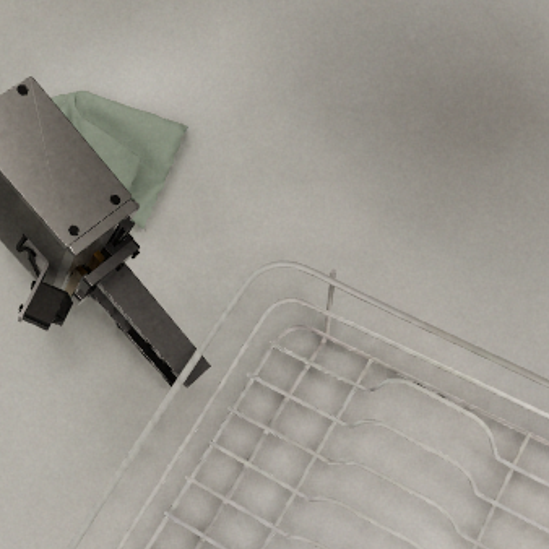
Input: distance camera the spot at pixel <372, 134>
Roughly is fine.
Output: ~23 inches.
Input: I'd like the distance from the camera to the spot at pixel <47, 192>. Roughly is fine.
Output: ~14 inches.
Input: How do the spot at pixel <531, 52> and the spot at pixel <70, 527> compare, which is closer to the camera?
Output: The spot at pixel <70, 527>.
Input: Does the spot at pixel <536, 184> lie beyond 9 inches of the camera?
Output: Yes.
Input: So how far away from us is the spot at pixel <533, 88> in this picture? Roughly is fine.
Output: ~23 inches.
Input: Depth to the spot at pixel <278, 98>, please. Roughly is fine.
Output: ~24 inches.
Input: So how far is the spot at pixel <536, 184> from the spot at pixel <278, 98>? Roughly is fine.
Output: ~9 inches.
